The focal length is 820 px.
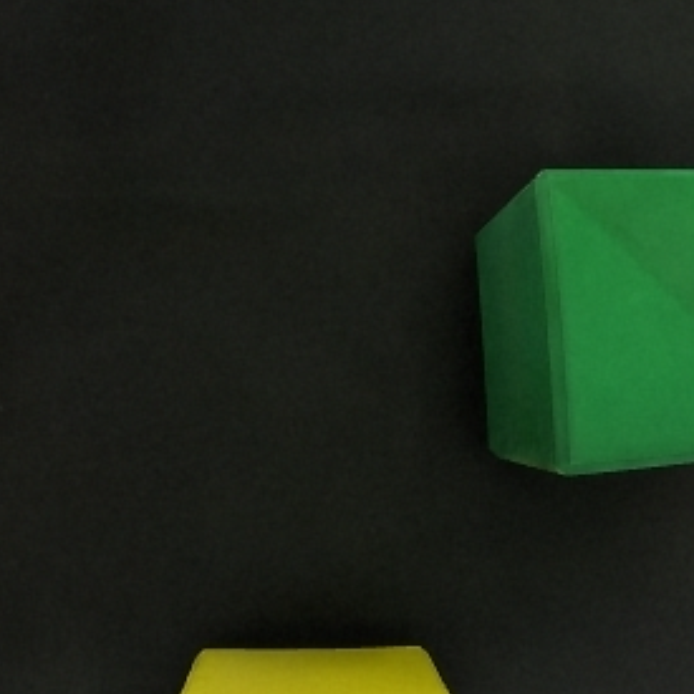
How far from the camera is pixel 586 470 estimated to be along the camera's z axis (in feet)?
0.41

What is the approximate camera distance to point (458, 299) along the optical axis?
0.582 ft

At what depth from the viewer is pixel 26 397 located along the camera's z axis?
17.1 cm

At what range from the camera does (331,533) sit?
0.17 metres

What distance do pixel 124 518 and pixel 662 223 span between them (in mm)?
123

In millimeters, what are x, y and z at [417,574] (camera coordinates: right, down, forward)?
(15, 49, 173)

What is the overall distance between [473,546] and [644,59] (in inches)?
4.83

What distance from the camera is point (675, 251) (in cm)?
12.8

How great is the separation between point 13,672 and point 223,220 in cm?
11.3

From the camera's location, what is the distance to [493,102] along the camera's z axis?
18.1 cm

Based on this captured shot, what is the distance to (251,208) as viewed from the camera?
0.18 metres

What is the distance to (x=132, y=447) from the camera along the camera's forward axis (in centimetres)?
17.1

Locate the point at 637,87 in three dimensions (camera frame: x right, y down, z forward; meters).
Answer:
(0.071, -0.062, 0.184)
